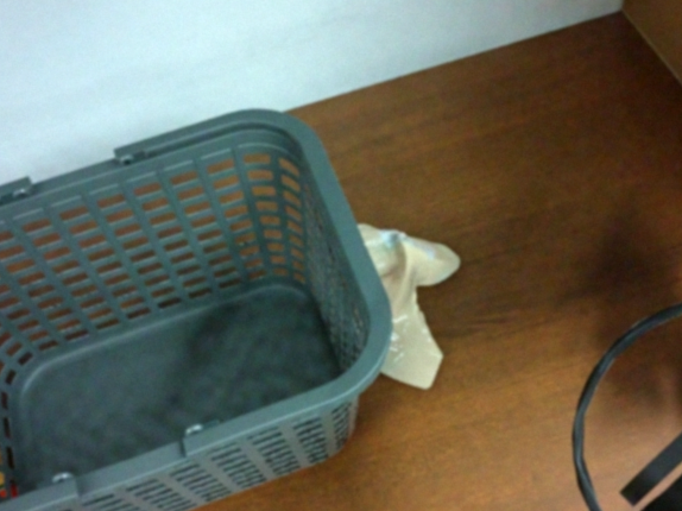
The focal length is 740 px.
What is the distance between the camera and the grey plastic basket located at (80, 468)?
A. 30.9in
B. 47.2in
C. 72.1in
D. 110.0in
A
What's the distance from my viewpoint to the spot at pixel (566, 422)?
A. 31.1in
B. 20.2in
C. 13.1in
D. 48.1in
A
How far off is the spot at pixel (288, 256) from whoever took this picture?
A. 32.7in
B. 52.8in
A
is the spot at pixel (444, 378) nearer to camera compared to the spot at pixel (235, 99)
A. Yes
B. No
A
